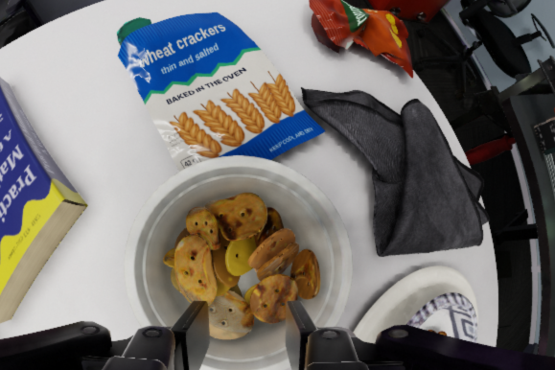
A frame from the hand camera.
the red snack bag at [383, 29] separation from fingertips: 31.6cm
fingertip-to-brown snack at [206, 289] lateral offset: 3.2cm to the left
sideways and up-down end effector shift to the surface at [30, 190]: 19.0cm to the left, then 6.5cm up
TCP correction for the dark grey towel at [425, 196]: 16.9cm to the right, then 6.4cm up
